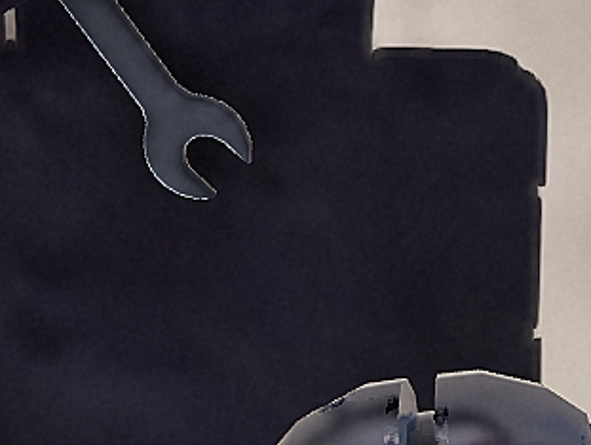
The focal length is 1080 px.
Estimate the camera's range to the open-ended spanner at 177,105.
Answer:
About 165 millimeters.
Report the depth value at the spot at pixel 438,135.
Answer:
About 163 millimeters.
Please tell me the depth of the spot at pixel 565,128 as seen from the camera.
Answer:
About 158 millimeters.
